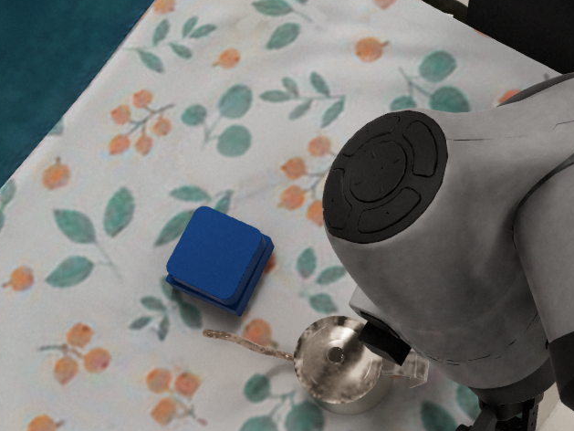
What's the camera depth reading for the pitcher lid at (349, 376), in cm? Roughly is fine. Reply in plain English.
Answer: The distance from the camera to the pitcher lid at (349, 376) comes out to 61cm.
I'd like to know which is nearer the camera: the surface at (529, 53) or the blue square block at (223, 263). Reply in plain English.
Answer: Between the surface at (529, 53) and the blue square block at (223, 263), the one more in the foreground is the blue square block at (223, 263).
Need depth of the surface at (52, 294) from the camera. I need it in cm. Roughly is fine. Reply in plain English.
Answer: Relative to the camera, the surface at (52, 294) sits at a depth of 74cm.
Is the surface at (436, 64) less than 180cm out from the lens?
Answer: Yes.
